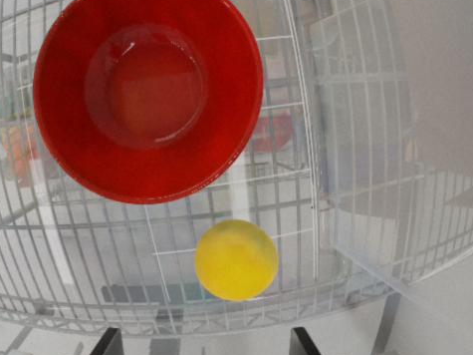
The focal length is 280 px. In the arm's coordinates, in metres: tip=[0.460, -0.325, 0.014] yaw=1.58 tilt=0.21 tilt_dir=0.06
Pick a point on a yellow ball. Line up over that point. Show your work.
Yellow ball: at (220, 253)
Spot straight below the gripper: (205, 273)
Offset right in the image ≈ 0.011 m
Offset up in the image ≈ 0.018 m
Image right, in the arm's axes = (cos(yaw), sin(yaw)) = (cos(1.58), sin(1.58)) = (-0.009, 1.000)
Image up, in the arm's axes = (-sin(yaw), cos(yaw)) = (-1.000, -0.009)
Move = offset right · image right + offset up · image up = 0.011 · (-0.009, 1.000) + 0.018 · (-1.000, -0.009) = (-0.018, 0.011) m
Goal = tip + move = (0.460, -0.325) + (-0.018, 0.011) = (0.442, -0.314) m
Distance to move = √((-0.018)² + 0.011²) = 0.021 m
Lined up before the move (within 0.02 m)? 0.021 ≥ 0.02, so no
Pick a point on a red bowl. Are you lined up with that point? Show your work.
Red bowl: at (182, 85)
Spot straight below the gripper: (205, 273)
Offset right in the image ≈ -0.018 m
Offset up in the image ≈ 0.137 m
Image right, in the arm's axes = (cos(yaw), sin(yaw)) = (cos(1.58), sin(1.58)) = (-0.009, 1.000)
Image up, in the arm's axes = (-sin(yaw), cos(yaw)) = (-1.000, -0.009)
Move = offset right · image right + offset up · image up = -0.018 · (-0.009, 1.000) + 0.137 · (-1.000, -0.009) = (-0.137, -0.019) m
Goal = tip + move = (0.460, -0.325) + (-0.137, -0.019) = (0.323, -0.344) m
Distance to move = √((-0.137)² + (-0.019)²) = 0.138 m
Lined up (within 0.02 m)? 0.138 ≥ 0.02, so no
